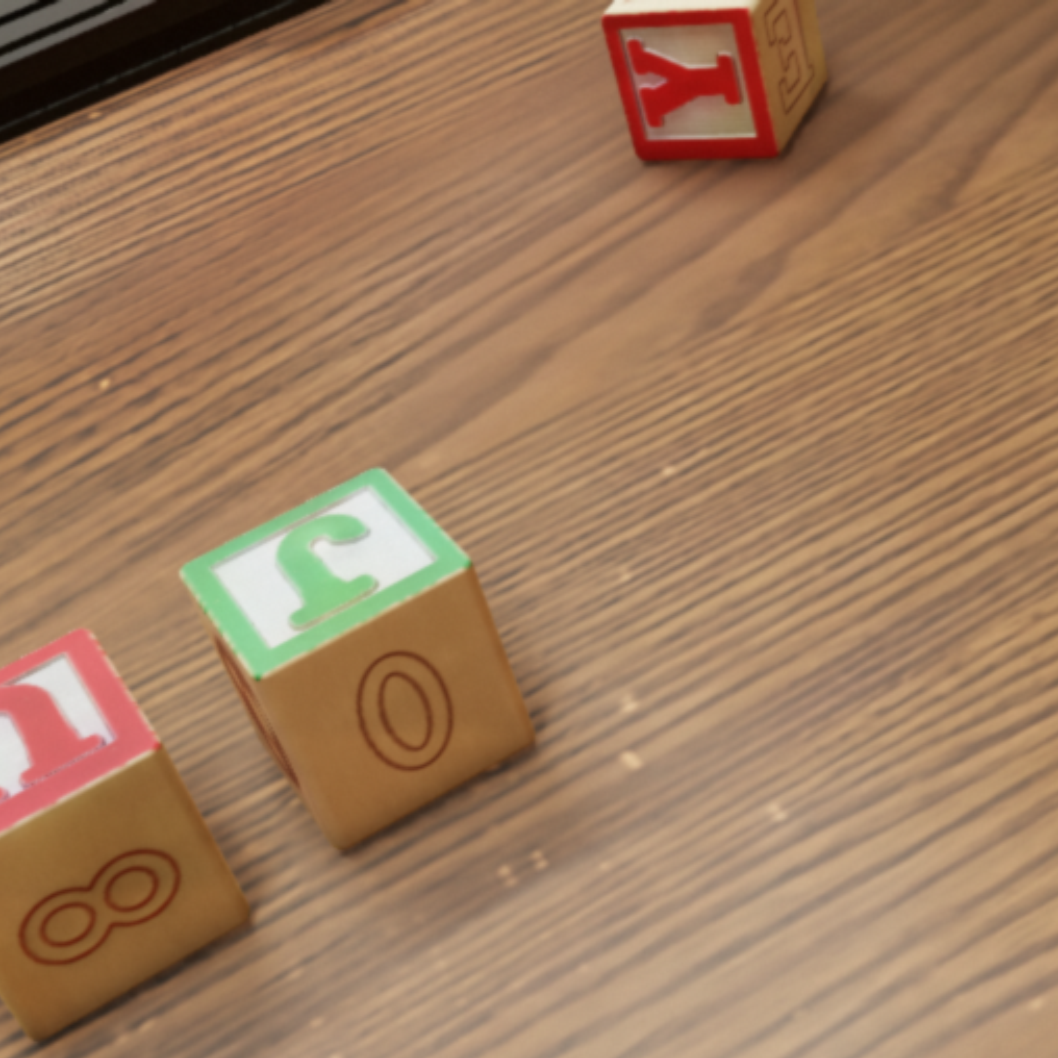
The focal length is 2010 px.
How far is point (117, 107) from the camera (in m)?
0.46
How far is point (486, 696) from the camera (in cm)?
25.3
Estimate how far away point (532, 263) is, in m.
0.36
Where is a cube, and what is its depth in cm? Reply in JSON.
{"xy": [332, 636], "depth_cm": 23.8}
